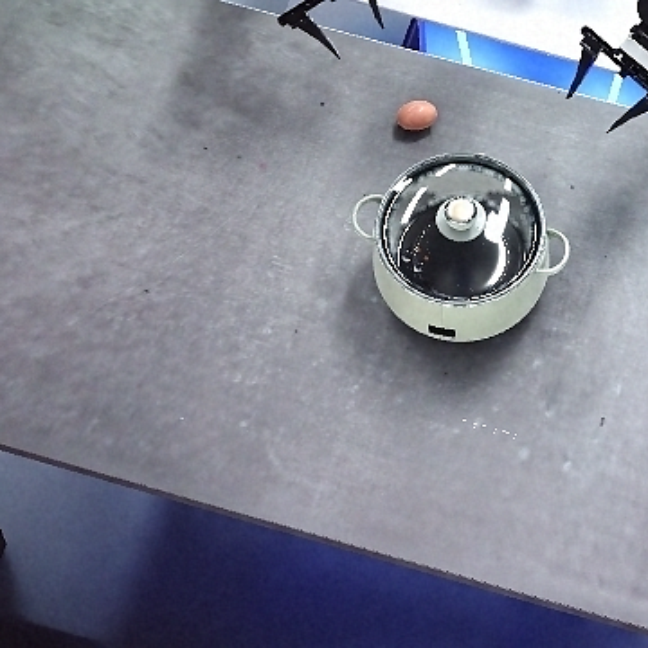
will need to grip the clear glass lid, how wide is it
23 centimeters
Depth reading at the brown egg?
471 centimeters
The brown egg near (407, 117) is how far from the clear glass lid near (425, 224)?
27 centimeters
